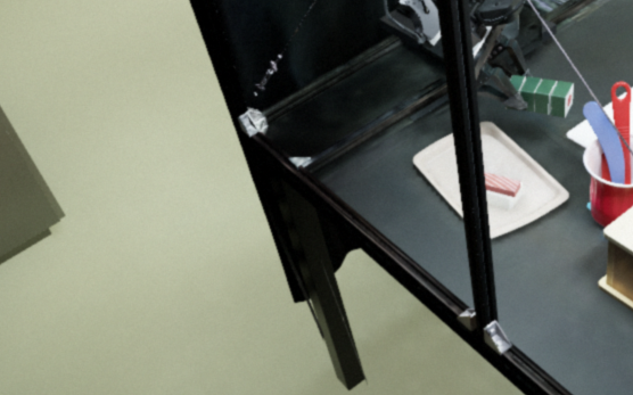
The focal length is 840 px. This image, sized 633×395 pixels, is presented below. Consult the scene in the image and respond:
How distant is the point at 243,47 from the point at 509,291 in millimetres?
597

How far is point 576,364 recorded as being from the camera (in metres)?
1.02

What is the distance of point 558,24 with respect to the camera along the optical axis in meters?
1.51

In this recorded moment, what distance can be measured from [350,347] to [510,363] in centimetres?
86.2

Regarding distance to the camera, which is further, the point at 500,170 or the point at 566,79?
the point at 566,79

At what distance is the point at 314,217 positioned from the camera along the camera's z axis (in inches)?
62.08

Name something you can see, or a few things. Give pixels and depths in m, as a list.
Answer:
- green block (541,97): 1.194 m
- red utensil (622,106): 1.104 m
- toy salmon slice (514,188): 1.191 m

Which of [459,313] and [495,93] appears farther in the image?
[495,93]

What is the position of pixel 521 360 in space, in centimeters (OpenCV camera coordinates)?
(25.1, 19.9, 102.0)

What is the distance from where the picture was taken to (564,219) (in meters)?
1.18

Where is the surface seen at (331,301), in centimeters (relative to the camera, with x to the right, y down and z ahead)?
(3.2, 21.5, 173.5)

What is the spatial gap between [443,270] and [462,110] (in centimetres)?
41.7

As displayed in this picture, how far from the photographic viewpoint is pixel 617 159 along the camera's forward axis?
1113 millimetres

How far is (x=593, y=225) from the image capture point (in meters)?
1.16

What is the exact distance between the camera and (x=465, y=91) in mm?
777

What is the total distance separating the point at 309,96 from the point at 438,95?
234 mm

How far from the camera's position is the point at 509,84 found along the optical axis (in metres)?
1.19

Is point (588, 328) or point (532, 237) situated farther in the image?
point (532, 237)
